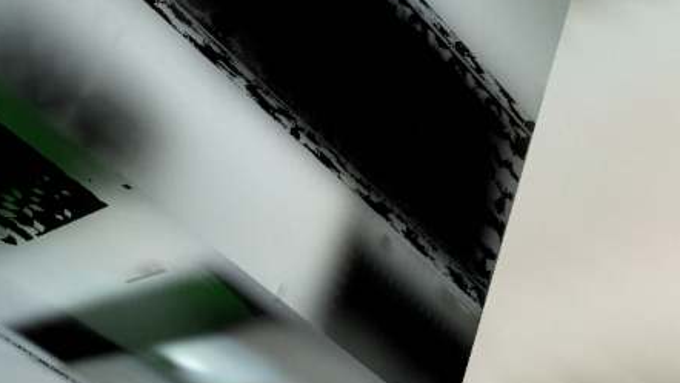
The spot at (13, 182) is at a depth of 2.78m.
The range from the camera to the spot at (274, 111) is 2.96m.
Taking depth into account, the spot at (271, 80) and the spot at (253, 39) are 0.15m apart.
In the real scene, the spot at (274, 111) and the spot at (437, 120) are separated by 0.82m, point to point.
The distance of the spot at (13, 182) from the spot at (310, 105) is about 0.98m.
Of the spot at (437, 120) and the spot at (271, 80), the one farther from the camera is the spot at (437, 120).
